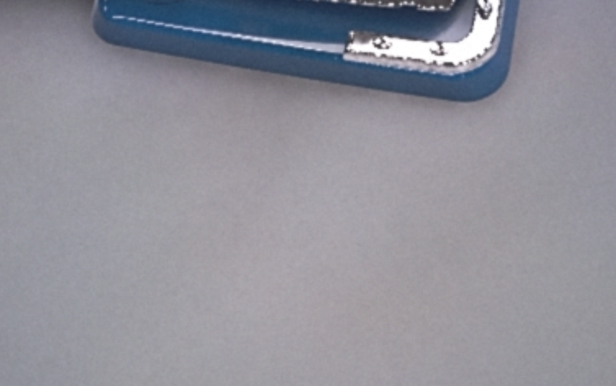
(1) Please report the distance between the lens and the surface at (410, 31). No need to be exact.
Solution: 0.84 meters
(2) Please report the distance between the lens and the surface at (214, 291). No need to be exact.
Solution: 0.82 meters
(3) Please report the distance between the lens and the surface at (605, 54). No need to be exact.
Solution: 0.85 meters
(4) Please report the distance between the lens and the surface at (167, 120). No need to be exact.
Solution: 0.85 meters
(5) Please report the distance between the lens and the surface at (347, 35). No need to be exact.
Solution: 0.84 meters
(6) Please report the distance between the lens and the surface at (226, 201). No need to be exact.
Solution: 0.83 meters
